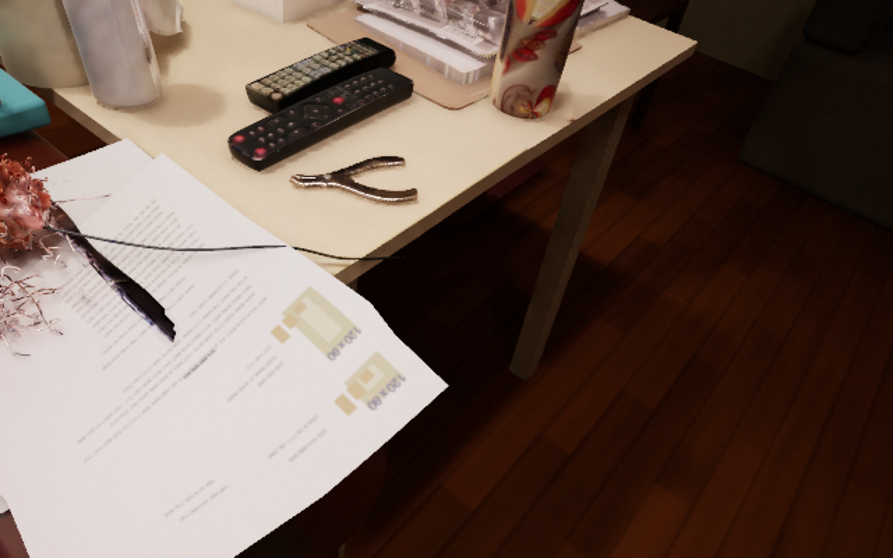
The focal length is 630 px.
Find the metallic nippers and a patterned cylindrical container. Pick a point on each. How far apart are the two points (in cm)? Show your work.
Metallic nippers: at (338, 177), depth ≈ 53.7 cm
Patterned cylindrical container: at (521, 77), depth ≈ 63.1 cm
Difference across the image ≈ 20.2 cm
Depth difference = 63.1 - 53.7 = 9.4 cm
Distance = √(difference across the image² + depth difference²) = √(20.2² + 9.4²) = 22.3 cm
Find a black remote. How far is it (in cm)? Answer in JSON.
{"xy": [316, 122], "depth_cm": 57.3}
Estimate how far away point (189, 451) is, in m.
0.33
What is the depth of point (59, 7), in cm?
54.8
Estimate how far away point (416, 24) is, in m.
0.74
